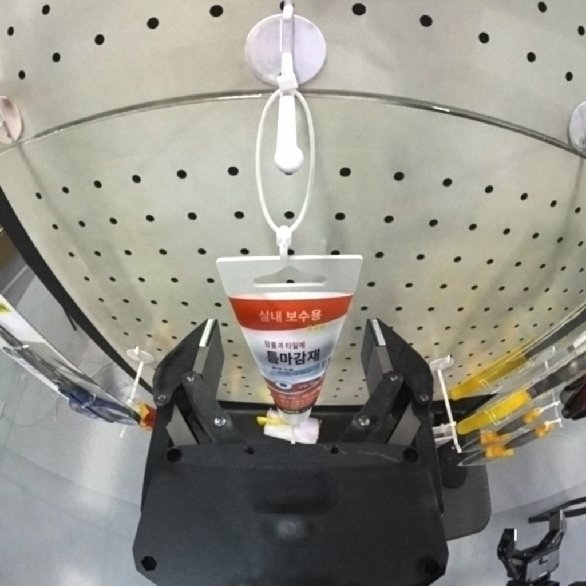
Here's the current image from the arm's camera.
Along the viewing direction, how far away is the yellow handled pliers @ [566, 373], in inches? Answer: 4.9 inches
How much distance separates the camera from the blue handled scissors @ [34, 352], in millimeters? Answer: 143 millimeters
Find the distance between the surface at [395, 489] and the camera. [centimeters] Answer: 6.8 centimeters
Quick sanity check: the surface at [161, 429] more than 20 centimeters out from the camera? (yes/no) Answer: no
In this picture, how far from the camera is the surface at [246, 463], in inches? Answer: 3.0 inches
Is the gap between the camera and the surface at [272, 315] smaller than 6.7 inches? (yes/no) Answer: yes
